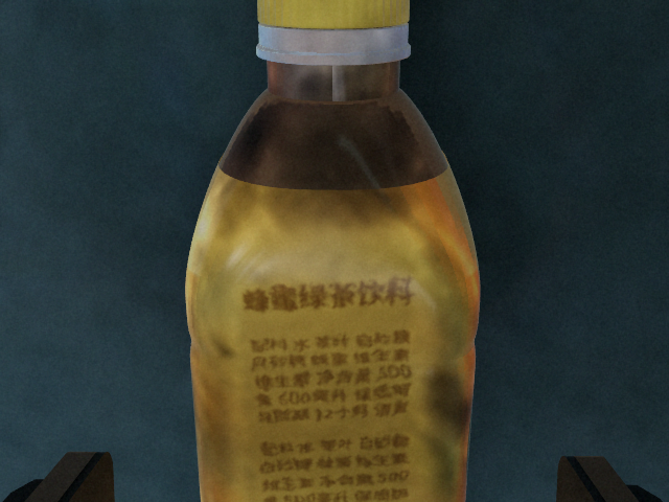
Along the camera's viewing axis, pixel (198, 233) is 16 centimetres out.
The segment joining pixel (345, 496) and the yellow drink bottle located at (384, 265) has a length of 5 centimetres.
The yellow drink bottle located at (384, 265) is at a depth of 15 centimetres.
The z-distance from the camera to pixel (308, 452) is 16 centimetres.
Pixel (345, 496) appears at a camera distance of 17 centimetres.
